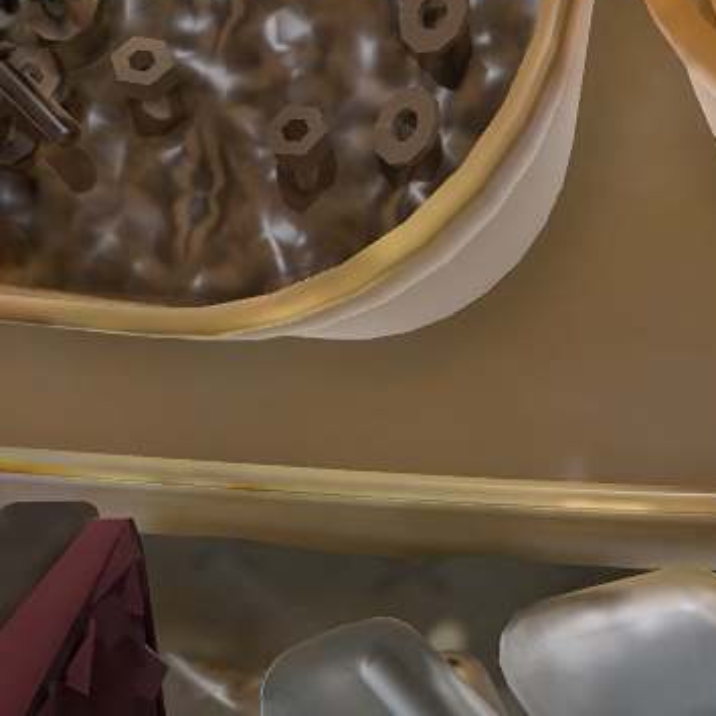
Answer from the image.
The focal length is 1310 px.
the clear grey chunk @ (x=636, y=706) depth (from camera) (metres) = 0.122
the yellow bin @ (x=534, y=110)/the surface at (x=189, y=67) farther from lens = surface at (x=189, y=67)
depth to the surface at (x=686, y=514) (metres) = 0.120
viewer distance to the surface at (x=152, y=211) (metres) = 0.197
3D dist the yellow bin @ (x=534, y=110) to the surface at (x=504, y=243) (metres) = 0.043
